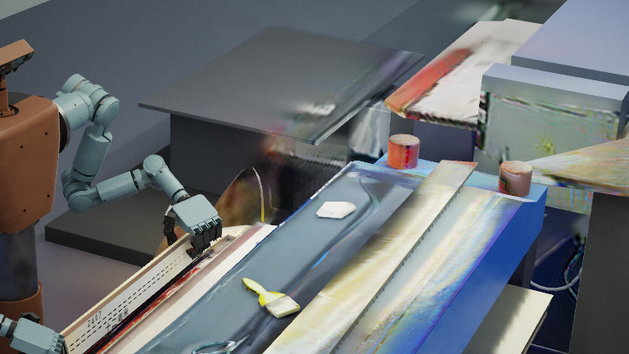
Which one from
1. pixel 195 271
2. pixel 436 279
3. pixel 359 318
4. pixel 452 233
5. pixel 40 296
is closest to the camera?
pixel 359 318

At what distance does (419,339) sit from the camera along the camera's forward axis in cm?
253.6

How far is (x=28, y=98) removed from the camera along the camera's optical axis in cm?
312.7

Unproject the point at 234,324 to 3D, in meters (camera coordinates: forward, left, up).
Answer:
(2.556, 0.170, -0.313)

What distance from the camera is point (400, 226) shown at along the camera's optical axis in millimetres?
2982

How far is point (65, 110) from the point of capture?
324.2 cm

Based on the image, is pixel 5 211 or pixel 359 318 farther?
pixel 5 211

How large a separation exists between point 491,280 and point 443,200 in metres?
0.251

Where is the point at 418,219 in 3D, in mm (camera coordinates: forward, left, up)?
(3024, -263, -106)

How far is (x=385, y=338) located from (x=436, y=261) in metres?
0.377

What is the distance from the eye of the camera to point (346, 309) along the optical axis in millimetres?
2604

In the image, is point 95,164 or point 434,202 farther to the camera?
point 95,164

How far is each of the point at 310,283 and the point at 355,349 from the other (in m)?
0.288

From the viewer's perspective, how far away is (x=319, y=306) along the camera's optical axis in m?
2.609

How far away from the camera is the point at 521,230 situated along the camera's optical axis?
127.61 inches

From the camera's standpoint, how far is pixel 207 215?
132.96 inches

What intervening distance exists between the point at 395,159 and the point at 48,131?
3.352 ft

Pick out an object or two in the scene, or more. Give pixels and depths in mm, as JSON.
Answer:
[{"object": "scissors", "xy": [233, 344], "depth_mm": 2470}, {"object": "small off-white slab", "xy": [330, 210], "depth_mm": 3059}, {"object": "yellow brush", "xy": [287, 307], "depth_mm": 2598}, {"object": "long wooden board", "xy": [320, 324], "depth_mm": 2544}]
